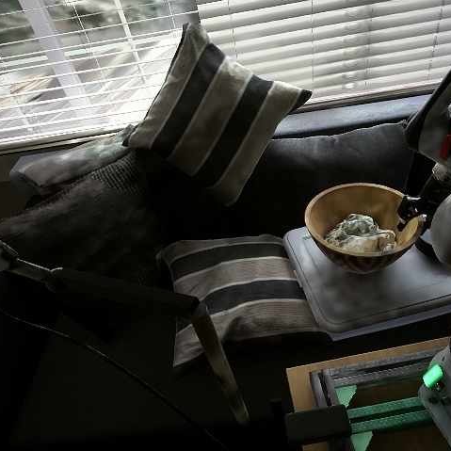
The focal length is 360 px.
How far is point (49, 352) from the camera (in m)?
1.166
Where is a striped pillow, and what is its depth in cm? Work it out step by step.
Location: (201, 104)
Edges: (181, 171), (243, 66)
Apparent size = √((243 - 181)² + (171 - 66)²) = 122 px
Physical size ≈ 37.0 cm
Distance from the camera = focal length · physical size / apparent size = 360 · 37.0 / 122 = 109.2 cm
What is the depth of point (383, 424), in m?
0.594
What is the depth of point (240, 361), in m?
1.056
